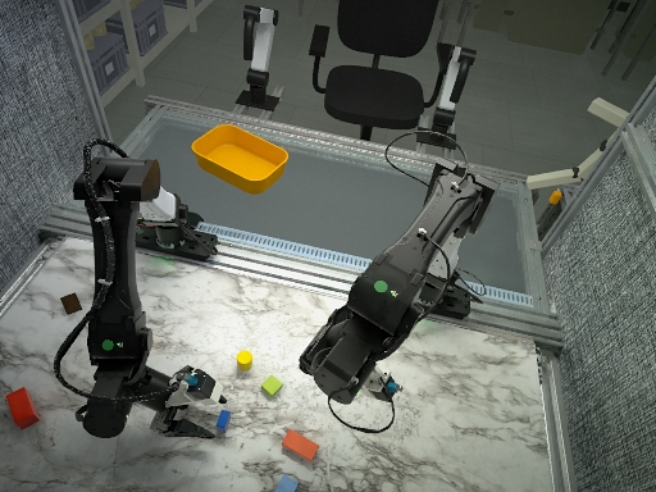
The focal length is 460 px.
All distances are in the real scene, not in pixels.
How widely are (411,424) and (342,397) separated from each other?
14.68 inches

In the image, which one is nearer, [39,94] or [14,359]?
[14,359]

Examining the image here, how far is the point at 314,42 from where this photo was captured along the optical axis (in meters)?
2.004

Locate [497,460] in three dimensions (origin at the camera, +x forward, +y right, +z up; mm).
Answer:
(834, 310, -392)

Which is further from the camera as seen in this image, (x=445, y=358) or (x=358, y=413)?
(x=445, y=358)

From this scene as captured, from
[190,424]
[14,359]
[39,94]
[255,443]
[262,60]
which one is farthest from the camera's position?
[262,60]

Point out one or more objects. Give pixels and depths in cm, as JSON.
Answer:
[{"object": "red block", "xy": [24, 409], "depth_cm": 77.5}, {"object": "orange-red block", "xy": [299, 441], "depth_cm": 80.3}]

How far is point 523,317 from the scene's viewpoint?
105.5 centimetres

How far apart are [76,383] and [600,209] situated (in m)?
1.122

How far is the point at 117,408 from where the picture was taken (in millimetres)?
648

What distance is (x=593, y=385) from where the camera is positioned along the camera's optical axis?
2.884 feet

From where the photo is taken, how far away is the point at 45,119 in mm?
1023

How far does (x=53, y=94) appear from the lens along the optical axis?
3.377ft

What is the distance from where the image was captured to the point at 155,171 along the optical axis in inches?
28.48

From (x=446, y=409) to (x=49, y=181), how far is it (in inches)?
40.36

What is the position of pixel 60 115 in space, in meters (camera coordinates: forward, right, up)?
(1.070, -0.627, 0.305)

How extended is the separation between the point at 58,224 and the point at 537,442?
1144 millimetres

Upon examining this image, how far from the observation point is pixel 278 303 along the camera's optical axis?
100.8 centimetres
